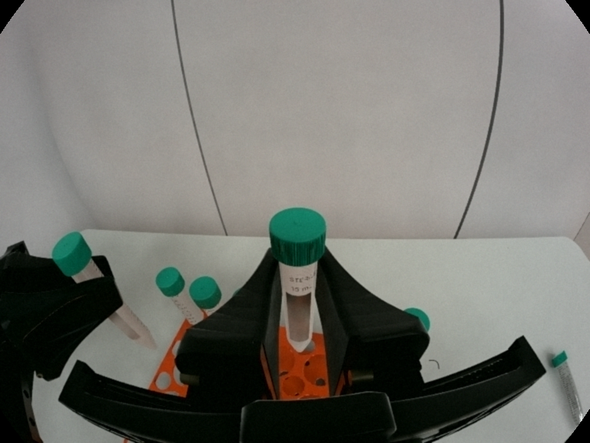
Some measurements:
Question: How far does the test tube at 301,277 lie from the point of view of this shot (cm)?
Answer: 9.9 cm

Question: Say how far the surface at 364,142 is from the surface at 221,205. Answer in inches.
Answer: 9.7 in

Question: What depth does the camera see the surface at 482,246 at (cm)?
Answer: 31.4 cm

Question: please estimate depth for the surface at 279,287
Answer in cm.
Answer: 10.3 cm

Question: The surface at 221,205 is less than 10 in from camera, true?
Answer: No

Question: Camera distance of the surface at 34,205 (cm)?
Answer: 31.1 cm

